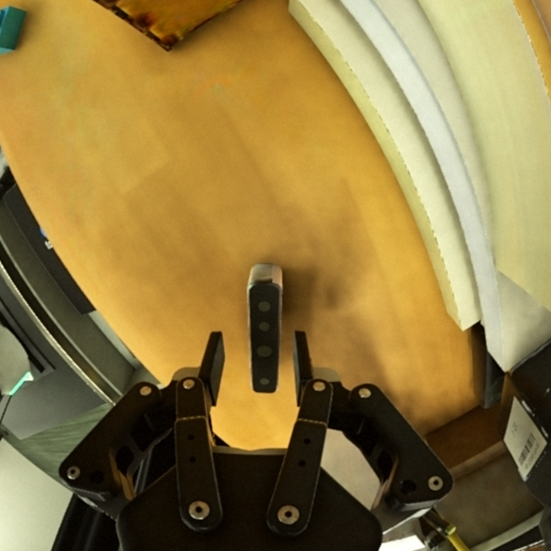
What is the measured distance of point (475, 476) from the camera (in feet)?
0.607

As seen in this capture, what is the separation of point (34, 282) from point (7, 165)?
164 mm

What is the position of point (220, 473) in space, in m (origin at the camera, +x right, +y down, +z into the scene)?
(-0.018, 0.065, 0.076)

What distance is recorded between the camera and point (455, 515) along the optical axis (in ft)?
0.531

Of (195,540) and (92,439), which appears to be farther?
(92,439)

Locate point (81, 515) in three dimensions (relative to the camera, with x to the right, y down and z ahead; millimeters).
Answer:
(-801, 994, 671)

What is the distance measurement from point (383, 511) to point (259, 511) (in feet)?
0.135

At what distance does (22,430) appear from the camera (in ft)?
2.238

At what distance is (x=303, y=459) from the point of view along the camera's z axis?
76mm

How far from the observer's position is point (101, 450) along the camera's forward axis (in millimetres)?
74

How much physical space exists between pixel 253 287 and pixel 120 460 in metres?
0.103

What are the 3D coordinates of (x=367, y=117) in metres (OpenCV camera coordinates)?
(0.045, -0.077, 0.119)

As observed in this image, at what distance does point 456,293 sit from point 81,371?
440 millimetres

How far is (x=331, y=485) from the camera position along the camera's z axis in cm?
7.2

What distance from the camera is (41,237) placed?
279 millimetres

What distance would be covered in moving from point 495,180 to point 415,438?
96mm

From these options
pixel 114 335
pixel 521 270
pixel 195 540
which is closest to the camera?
pixel 195 540

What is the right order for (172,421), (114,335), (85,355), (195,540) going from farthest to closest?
(114,335), (85,355), (172,421), (195,540)

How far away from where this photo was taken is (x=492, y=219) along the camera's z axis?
0.286 feet

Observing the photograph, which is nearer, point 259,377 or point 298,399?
point 298,399

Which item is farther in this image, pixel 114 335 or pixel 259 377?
pixel 114 335

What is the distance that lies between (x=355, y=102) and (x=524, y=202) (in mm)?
93

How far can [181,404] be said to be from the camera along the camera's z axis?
0.327 feet
